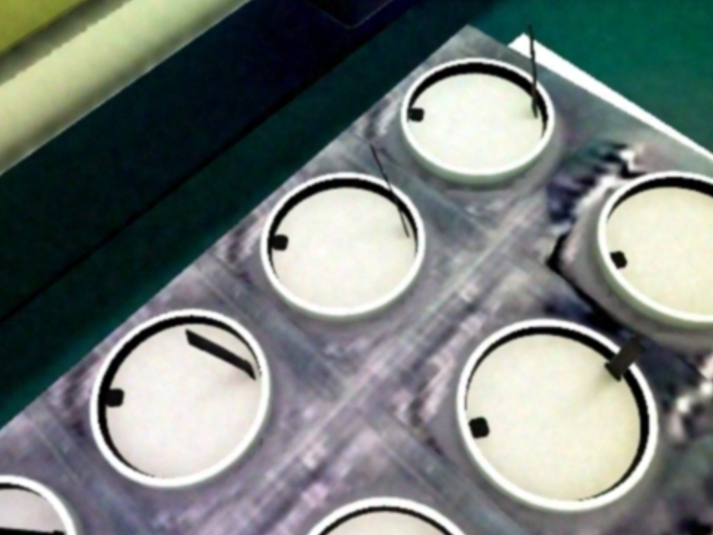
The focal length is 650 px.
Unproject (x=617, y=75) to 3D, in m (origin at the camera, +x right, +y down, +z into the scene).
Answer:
(0.126, -0.093, 0.321)

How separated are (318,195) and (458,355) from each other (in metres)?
0.065

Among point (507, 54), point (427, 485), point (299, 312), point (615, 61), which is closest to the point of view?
point (427, 485)

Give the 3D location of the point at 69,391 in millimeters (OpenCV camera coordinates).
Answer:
(-80, 35, 180)

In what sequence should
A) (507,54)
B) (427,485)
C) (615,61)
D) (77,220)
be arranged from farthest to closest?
(615,61) → (77,220) → (507,54) → (427,485)

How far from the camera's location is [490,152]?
0.675 feet

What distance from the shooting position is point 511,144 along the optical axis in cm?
20.7

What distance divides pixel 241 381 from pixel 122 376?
0.109 ft

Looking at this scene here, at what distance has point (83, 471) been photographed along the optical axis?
6.57 inches

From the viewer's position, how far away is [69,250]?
0.291m

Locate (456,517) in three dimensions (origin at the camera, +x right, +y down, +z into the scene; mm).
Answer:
(24, 61, 160)

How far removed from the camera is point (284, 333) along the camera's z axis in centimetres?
18.2

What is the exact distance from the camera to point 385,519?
156 millimetres

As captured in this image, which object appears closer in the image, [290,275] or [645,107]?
[290,275]

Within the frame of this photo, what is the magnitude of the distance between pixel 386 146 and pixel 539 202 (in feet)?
0.172

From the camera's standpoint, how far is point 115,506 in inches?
6.39

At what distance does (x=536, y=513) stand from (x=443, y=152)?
10.8 cm

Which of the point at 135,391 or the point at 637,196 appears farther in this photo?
the point at 637,196

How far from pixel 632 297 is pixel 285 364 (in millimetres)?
95

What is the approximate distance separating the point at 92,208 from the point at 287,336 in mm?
165

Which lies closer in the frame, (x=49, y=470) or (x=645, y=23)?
(x=49, y=470)

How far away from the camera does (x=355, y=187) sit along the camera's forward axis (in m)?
0.202

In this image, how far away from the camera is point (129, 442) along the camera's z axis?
0.168m
